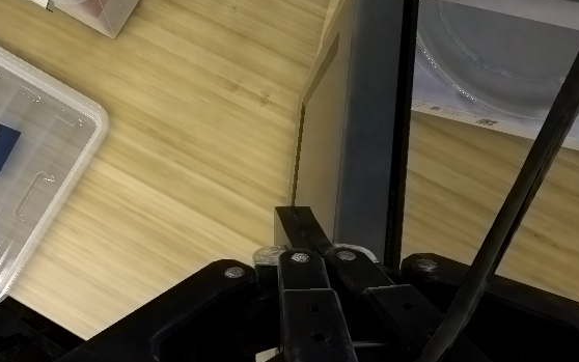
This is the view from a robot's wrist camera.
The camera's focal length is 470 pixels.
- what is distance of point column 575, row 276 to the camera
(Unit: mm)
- approx. 506 millimetres
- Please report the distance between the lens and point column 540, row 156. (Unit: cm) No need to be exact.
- approx. 8 centimetres
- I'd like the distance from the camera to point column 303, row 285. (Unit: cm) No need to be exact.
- approx. 11 centimetres
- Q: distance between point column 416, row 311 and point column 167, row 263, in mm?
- approx. 395 millimetres
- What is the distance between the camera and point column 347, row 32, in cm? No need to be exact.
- approx. 25 centimetres
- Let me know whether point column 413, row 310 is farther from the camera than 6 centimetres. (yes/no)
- yes
